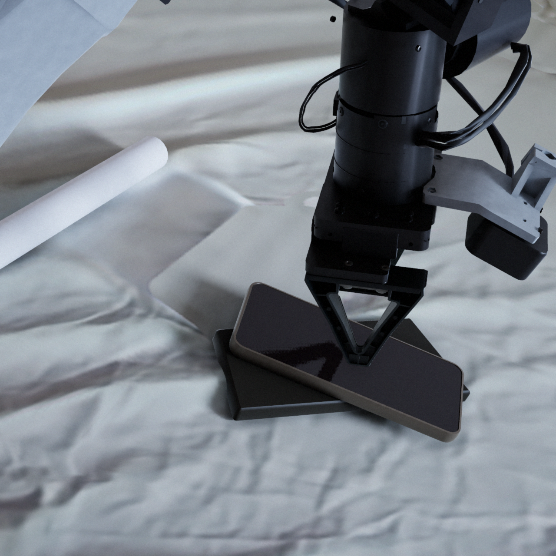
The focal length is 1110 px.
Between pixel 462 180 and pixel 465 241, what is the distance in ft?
0.12

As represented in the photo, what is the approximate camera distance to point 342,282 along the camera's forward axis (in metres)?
0.62

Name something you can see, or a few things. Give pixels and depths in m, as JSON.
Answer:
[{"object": "white paper roll", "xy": [24, 228], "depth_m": 0.703}, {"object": "black smartphone", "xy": [302, 344], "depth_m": 0.725}, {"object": "flat black slab", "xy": [273, 395], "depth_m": 0.693}]

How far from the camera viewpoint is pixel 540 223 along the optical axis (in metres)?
0.65

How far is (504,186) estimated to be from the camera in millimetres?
649

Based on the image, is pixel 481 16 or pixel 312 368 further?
pixel 312 368

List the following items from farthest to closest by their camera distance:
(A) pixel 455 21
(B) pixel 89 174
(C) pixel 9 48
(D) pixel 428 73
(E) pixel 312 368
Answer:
1. (B) pixel 89 174
2. (E) pixel 312 368
3. (D) pixel 428 73
4. (A) pixel 455 21
5. (C) pixel 9 48

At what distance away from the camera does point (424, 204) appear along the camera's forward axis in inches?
24.95

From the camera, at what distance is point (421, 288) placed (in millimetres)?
611

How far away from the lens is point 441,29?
560mm

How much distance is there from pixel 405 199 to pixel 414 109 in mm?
56

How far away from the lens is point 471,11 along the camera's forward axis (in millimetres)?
548

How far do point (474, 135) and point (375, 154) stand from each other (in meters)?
0.06

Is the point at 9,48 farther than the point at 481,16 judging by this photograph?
No

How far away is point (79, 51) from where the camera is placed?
358 mm

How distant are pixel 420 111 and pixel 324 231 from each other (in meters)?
0.08

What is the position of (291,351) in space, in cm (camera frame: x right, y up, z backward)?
(0.9, -4.7, -71.5)

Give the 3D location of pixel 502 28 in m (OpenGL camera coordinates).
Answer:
(0.128, 0.142, -0.634)
